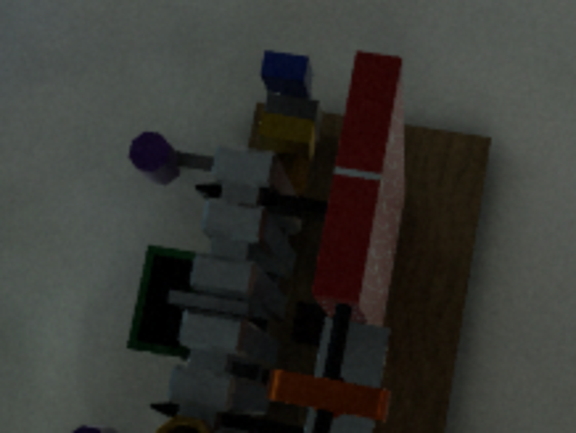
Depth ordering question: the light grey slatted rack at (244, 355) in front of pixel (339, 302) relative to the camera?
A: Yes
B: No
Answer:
B
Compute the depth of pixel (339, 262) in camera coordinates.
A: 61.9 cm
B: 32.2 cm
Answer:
B
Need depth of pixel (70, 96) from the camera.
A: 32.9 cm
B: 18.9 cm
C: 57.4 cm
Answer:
C
